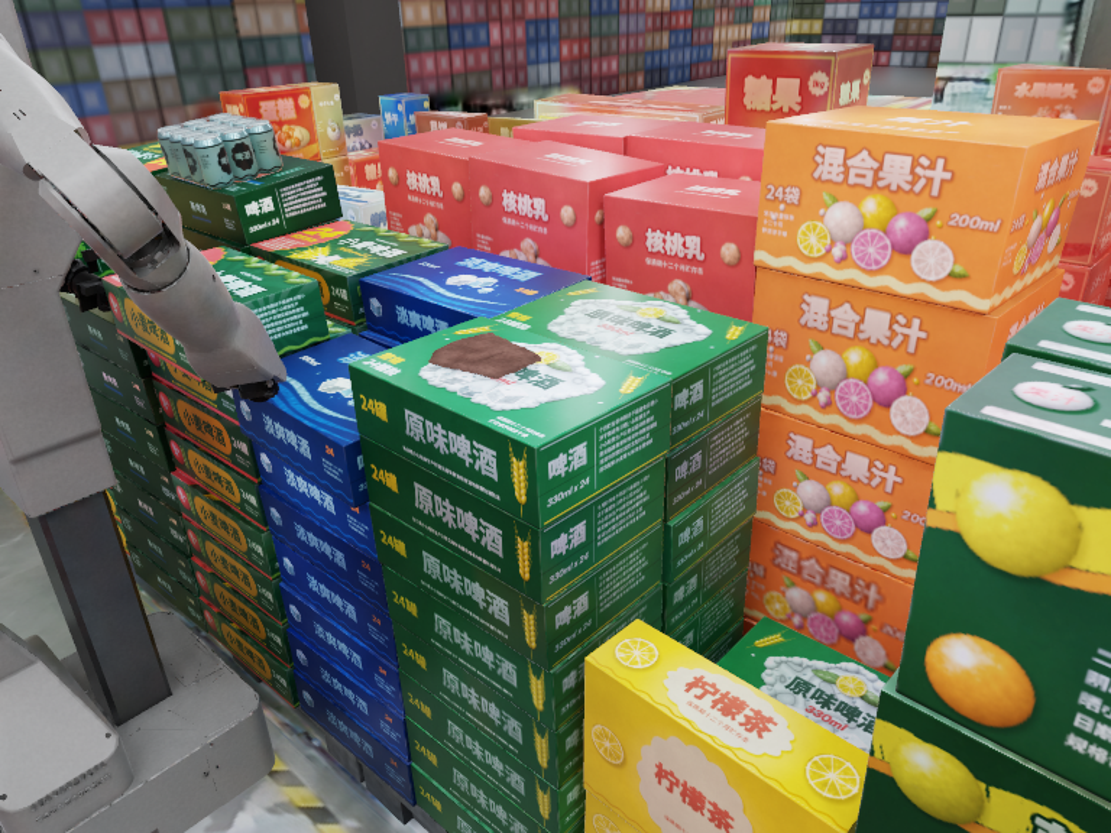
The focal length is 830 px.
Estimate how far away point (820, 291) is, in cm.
139.0
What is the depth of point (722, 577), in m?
1.496
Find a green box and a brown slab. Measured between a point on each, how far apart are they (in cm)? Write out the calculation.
Green box: pixel (580, 447), depth ≈ 106.1 cm
Brown slab: pixel (494, 363), depth ≈ 120.8 cm
Difference across the image ≈ 17.0 cm
Depth difference = 120.8 − 106.1 = 14.7 cm
Total distance = √(difference across the image² + depth difference²) = √(17.0² + 14.7²) = 22.5 cm
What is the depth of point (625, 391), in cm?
113.3
